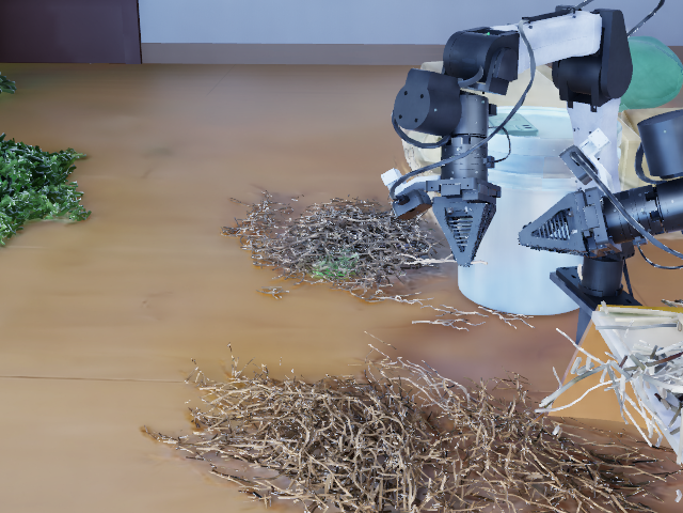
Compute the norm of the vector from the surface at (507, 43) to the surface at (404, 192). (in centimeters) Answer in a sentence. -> A string stretched from the surface at (507, 43) to the surface at (404, 192) would measure 22 cm.
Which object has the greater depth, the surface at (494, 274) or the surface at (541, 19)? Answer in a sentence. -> When the surface at (494, 274) and the surface at (541, 19) are compared by camera distance, the farther is the surface at (494, 274).
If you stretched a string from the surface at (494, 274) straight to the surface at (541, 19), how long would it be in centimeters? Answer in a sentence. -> Measured point to point, the surface at (494, 274) and the surface at (541, 19) are 60 cm apart.
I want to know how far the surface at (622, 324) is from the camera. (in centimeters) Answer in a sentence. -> Relative to the camera, the surface at (622, 324) sits at a depth of 62 cm.
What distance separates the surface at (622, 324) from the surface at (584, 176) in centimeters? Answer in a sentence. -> The distance separating the surface at (622, 324) and the surface at (584, 176) is roughly 44 cm.
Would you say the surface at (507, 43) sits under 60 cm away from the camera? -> Nope
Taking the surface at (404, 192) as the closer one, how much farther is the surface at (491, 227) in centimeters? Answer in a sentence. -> The extra depth of the surface at (491, 227) over the surface at (404, 192) is 49 cm.
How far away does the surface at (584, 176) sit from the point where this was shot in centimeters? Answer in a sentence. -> The distance from the camera to the surface at (584, 176) comes out to 103 cm.
